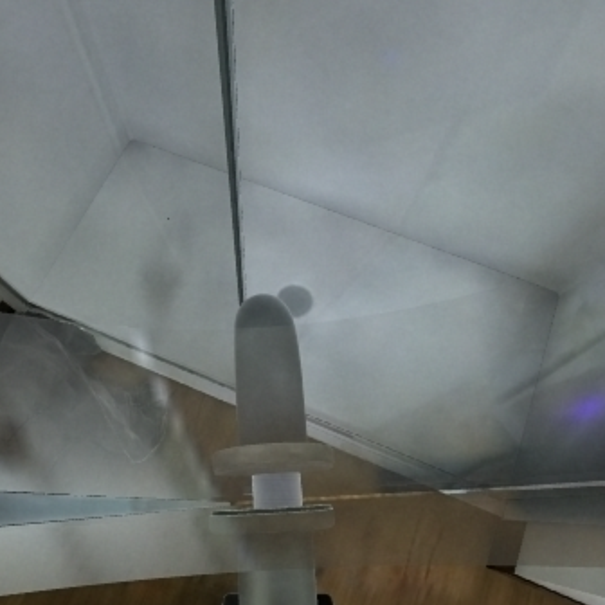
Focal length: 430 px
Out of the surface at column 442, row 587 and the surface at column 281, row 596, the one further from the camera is the surface at column 442, row 587.
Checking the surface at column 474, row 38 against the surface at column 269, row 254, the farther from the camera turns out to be the surface at column 269, row 254.
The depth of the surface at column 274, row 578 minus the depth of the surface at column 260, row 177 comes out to -147.1 cm.
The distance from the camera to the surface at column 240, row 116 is 137.2 cm.
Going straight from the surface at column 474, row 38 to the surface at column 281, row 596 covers 112.9 cm.
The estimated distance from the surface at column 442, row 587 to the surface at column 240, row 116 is 143.3 cm.
